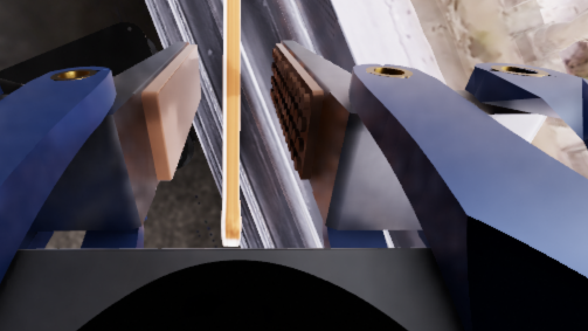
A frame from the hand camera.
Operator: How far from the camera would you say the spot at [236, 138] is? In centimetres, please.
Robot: Approx. 11.2 cm
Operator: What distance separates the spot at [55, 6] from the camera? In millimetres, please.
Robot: Approx. 882 mm
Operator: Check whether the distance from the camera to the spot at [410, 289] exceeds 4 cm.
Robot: No
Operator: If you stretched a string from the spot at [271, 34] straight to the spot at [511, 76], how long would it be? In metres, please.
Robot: Approx. 0.118 m
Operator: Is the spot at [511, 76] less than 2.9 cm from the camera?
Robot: No
